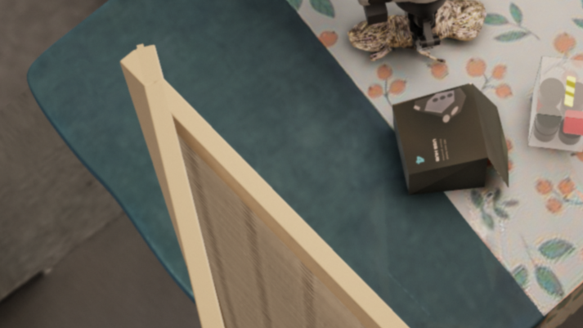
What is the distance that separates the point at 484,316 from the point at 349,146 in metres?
0.287

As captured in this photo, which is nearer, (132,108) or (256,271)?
(256,271)

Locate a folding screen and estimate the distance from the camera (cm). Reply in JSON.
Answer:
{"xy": [242, 282], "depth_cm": 152.7}

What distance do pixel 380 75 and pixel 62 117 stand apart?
16.84 inches

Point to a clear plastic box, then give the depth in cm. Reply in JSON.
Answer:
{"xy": [571, 95], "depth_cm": 205.5}

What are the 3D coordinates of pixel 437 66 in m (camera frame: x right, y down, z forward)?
(0.196, -0.130, 2.199)

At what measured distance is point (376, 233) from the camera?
212.0cm

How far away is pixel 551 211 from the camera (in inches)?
83.52

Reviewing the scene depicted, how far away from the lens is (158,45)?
2.225 meters

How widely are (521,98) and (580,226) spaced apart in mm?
191

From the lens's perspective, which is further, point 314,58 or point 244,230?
point 314,58

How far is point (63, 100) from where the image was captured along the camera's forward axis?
2.202 meters

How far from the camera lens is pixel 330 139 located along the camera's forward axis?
85.36 inches

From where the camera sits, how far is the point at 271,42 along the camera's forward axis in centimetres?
222.1

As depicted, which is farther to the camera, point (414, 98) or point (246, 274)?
point (414, 98)

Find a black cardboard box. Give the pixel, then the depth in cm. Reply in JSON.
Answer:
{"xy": [446, 134], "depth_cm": 206.0}

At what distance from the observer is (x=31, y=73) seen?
7.275 feet

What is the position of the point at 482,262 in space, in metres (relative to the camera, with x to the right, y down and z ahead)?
(0.244, 0.126, 2.101)

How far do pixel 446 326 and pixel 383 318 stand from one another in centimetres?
96.2

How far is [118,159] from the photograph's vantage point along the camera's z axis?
2.169m
